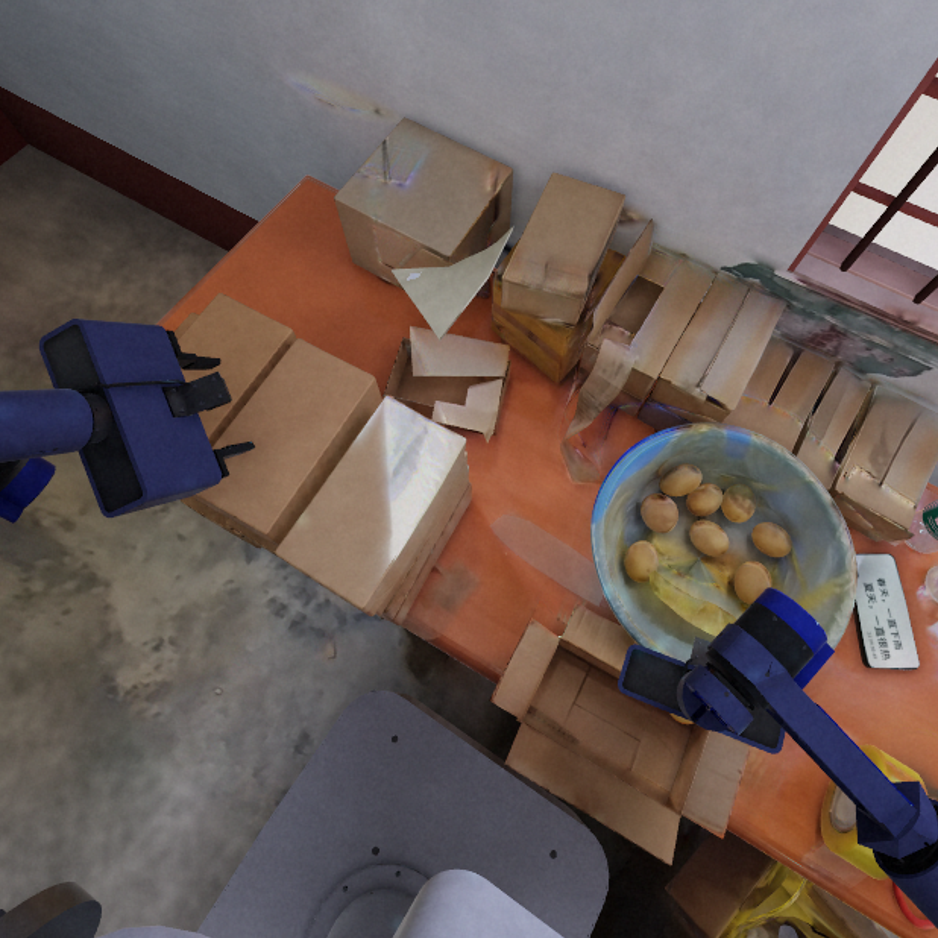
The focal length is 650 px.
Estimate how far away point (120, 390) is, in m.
0.499
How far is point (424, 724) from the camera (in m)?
1.188
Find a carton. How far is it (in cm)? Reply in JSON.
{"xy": [644, 311], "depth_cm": 103.9}
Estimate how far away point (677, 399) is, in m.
0.934
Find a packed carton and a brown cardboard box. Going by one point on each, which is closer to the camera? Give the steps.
Packed carton: pixel (418, 463), depth ≈ 69.9 cm
Brown cardboard box: pixel (448, 190), depth ≈ 101.3 cm
Comparison: 69.9 < 101.3
Closer: packed carton
